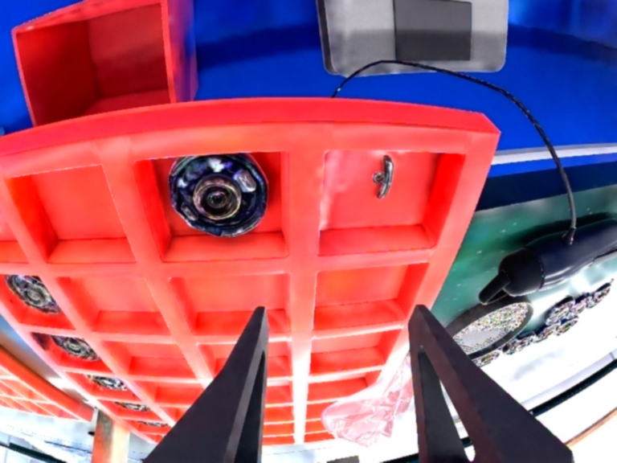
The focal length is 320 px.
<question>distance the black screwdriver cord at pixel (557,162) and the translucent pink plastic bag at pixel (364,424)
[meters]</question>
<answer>0.299</answer>
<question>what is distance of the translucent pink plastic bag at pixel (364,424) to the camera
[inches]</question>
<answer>11.2</answer>
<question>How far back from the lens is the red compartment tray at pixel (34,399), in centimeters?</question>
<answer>30.8</answer>
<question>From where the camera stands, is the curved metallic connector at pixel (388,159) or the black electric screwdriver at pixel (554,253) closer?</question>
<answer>curved metallic connector</answer>
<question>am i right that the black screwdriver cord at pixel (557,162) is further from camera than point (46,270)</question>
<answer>yes</answer>
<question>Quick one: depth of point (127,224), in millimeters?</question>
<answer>136</answer>
